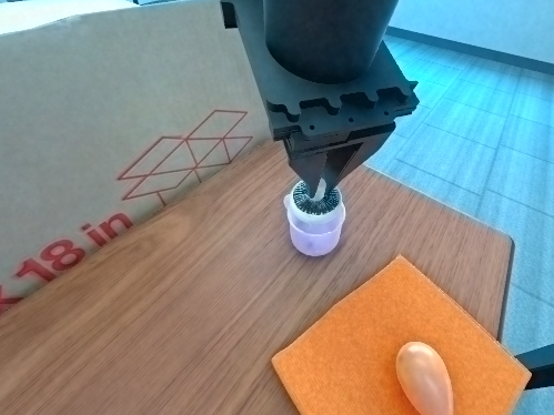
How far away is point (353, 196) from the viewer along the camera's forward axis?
28.3 cm

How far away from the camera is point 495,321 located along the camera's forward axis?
185 millimetres

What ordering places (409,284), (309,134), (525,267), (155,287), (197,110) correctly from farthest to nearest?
(525,267) → (197,110) → (155,287) → (409,284) → (309,134)

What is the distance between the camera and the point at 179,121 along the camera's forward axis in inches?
10.33

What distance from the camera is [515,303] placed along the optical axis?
78.4 centimetres

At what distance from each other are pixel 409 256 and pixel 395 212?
5.5cm

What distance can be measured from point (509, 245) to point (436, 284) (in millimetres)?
102

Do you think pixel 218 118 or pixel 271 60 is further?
pixel 218 118

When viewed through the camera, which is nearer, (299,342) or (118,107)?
(299,342)

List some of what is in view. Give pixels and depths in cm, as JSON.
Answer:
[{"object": "egg", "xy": [417, 368], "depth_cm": 14.8}]

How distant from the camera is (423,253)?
0.751ft

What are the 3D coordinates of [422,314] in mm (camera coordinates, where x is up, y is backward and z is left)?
(-87, -191, -122)

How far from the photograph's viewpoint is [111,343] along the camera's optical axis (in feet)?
0.734

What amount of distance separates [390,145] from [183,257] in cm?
145.1

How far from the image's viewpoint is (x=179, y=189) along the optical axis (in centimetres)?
30.9

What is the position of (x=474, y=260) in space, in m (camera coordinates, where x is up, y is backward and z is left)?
(-0.052, -0.217, -0.200)

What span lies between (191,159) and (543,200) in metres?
1.647

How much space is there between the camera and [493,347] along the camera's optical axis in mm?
170
